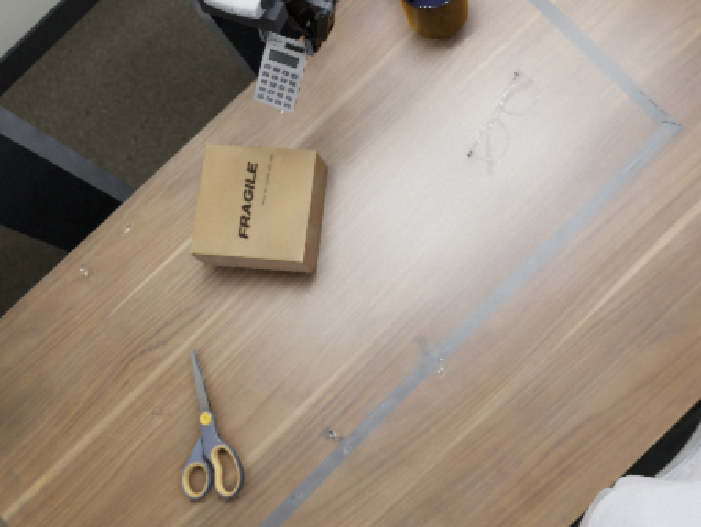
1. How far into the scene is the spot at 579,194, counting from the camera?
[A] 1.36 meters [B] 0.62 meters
[A] 1.36 meters
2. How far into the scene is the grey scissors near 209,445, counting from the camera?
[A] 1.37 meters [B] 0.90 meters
[A] 1.37 meters
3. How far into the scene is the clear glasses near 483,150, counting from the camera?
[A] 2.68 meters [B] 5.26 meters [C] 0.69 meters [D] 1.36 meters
[D] 1.36 meters
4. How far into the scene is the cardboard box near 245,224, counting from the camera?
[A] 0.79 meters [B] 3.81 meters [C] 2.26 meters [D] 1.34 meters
[D] 1.34 meters
